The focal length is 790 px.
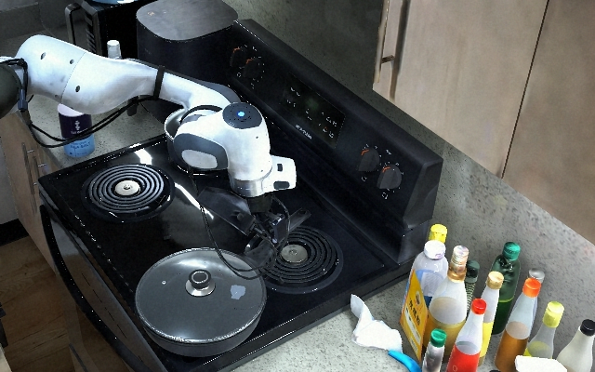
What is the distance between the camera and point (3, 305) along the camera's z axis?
289.7cm

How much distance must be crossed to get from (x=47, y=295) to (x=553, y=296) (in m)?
1.974

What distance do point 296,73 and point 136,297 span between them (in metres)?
0.687

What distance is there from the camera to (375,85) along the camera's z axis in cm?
139.6

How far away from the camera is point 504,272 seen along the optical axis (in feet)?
5.378

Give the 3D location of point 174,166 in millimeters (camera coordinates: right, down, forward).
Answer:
(-324, -50, 2083)

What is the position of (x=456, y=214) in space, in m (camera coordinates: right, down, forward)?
(0.359, 0.064, 1.795)

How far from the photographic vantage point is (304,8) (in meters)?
2.022

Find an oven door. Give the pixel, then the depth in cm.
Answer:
(82,308), 177.9 cm

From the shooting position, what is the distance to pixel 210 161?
1.463m

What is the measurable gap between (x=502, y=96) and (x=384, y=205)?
64.7 centimetres

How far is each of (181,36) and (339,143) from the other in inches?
23.18

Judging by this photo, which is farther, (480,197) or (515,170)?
(480,197)

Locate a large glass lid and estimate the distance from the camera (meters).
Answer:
(175, 302), 1.588 meters

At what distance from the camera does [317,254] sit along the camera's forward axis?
183.1cm

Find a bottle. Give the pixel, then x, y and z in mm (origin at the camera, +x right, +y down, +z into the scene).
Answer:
[469,348], at (332, 313, 1528)

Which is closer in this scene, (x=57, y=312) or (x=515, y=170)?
(x=515, y=170)

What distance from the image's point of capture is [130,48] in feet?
7.896

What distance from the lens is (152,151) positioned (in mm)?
2140

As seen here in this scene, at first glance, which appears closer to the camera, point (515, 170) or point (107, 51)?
point (515, 170)

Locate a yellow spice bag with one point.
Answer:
(412,313)
